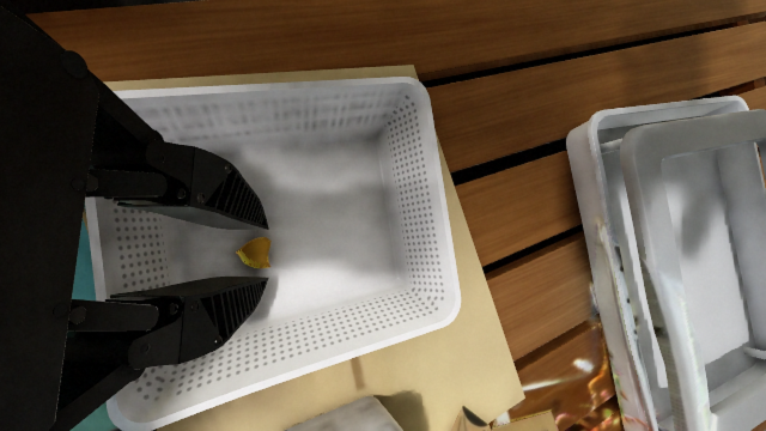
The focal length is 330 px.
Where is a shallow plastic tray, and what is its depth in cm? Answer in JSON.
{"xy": [711, 134], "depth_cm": 25.4}
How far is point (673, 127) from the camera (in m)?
0.241
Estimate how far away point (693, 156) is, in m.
0.329
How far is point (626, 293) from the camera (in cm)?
24.7
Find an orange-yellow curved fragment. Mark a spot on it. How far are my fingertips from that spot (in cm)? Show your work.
Where the fingertips would meet: pixel (244, 253), depth ≈ 17.5 cm
Orange-yellow curved fragment: pixel (251, 253), depth ≈ 18.1 cm
Forward = object depth - fingertip depth = 18.1 - 17.5 = 0.6 cm
Right of the fingertips ≈ 0.2 cm
Down from the fingertips ≈ 0.1 cm
Total distance = sqrt(forward^2 + right^2 + down^2) = sqrt(0.6^2 + 0.2^2 + 0.1^2) = 0.6 cm
